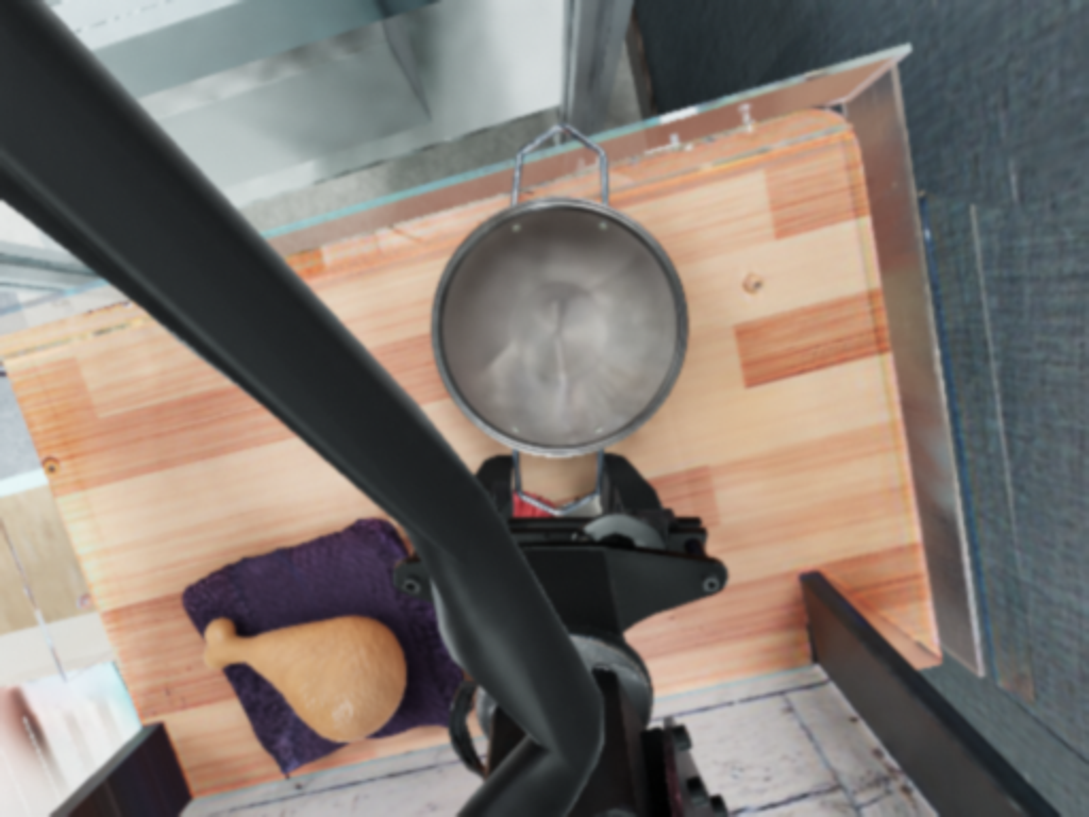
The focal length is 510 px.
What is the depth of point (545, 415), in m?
0.225
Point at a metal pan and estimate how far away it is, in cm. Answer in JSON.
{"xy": [537, 356], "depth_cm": 23.0}
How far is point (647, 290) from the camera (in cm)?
21.2
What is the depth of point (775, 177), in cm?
22.3
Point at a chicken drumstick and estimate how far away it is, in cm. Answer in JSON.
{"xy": [360, 662], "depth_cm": 21.4}
